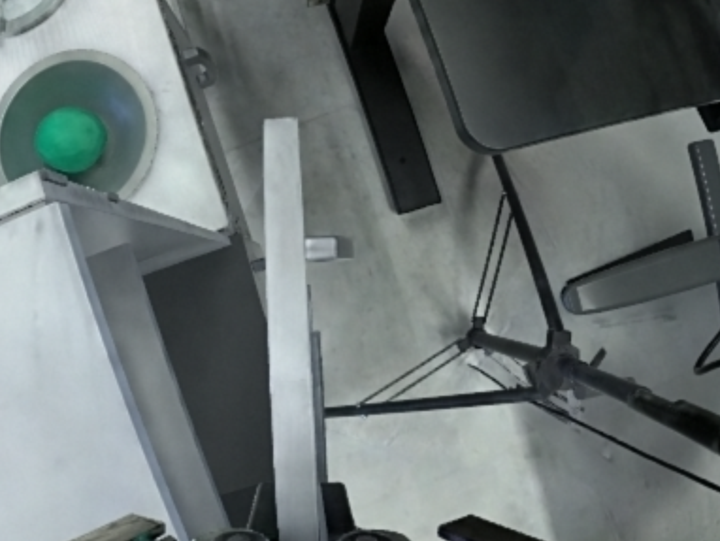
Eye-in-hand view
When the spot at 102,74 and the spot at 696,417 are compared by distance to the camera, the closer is the spot at 696,417.
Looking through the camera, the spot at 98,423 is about 175 mm away.
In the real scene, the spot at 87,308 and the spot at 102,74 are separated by 460 mm, point to point.
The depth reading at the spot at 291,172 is 157 mm.
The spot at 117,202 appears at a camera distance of 252 mm.
